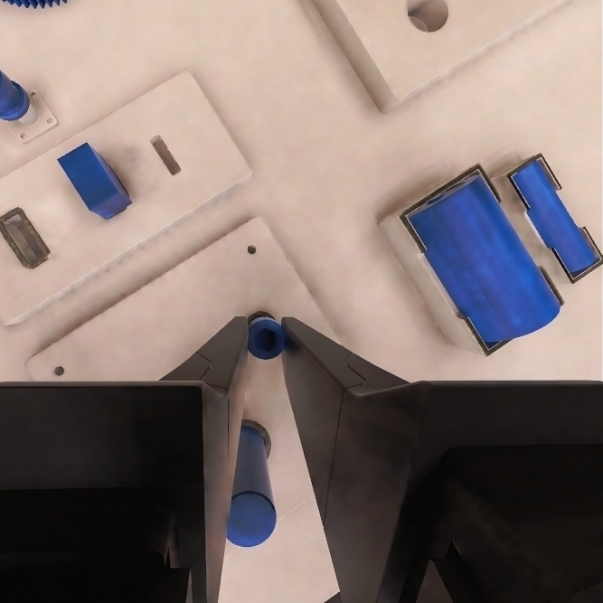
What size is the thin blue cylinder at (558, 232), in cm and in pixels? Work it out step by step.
Physical span: about 5.0 cm
Edges: (520, 169), (581, 269)
Span in pixels = sqrt((581 - 520)^2 + (269 - 169)^2) = 117 px
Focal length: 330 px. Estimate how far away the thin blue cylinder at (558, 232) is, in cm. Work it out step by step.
Depth = focal length * physical span / span in pixels = 330 * 5.0 / 117 = 14.1 cm
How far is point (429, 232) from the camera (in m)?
0.122
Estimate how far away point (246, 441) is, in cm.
12.1
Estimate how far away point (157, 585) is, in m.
0.036
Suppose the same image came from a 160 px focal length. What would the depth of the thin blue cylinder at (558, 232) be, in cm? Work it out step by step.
Depth = focal length * physical span / span in pixels = 160 * 5.0 / 117 = 6.8 cm
